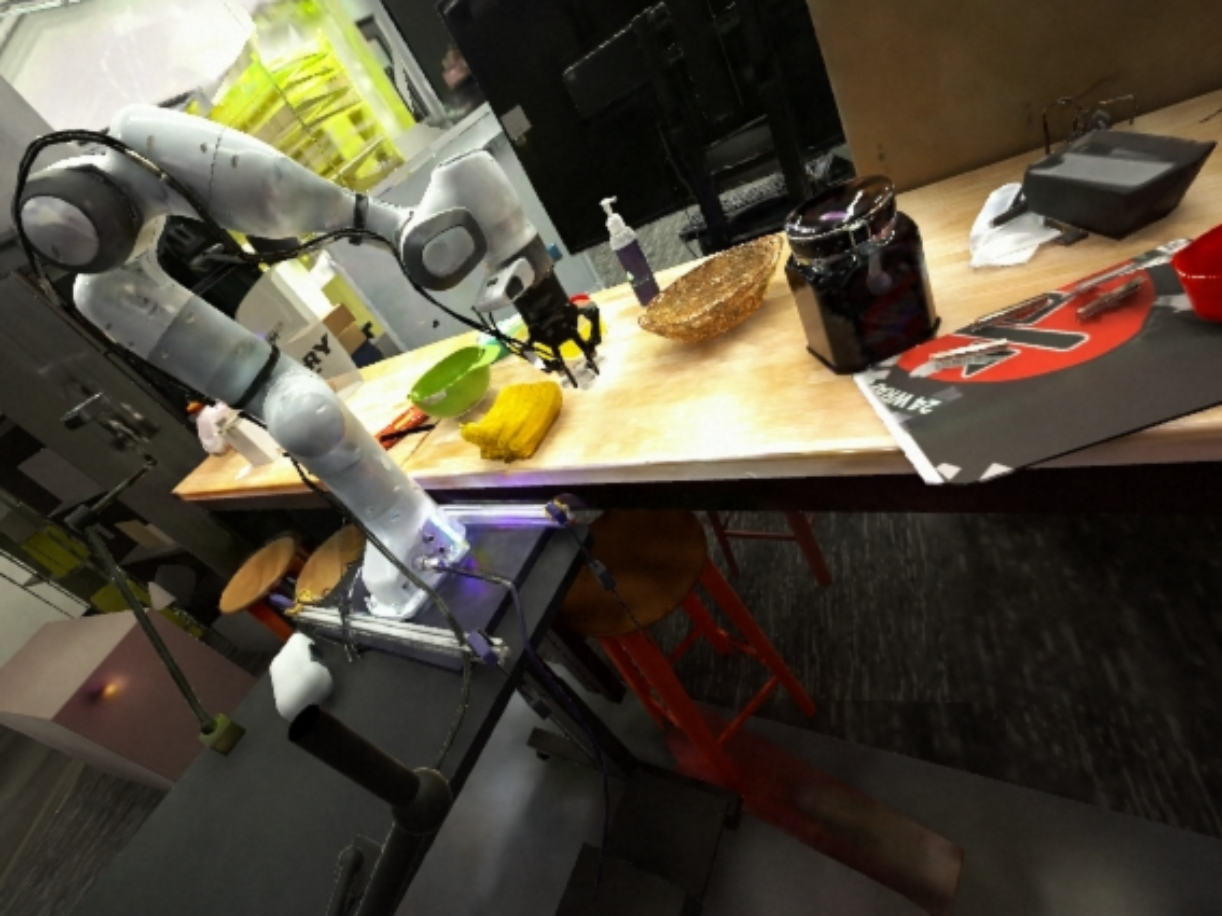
How much length does the black canister at x=861, y=272 have in centimeters?
Roughly 20.2 cm
what's the real distance the red container at x=1205, y=270 to the black canister at x=861, y=272
In centimeters, please.
Roughly 26.7 cm
Measure the green bowl at x=460, y=391 to the stool at x=654, y=591, straight line. In centimeters, please.
Roughly 54.7 cm
I want the one farther from the camera, the stool at x=654, y=591 or the red container at x=1205, y=270.
The stool
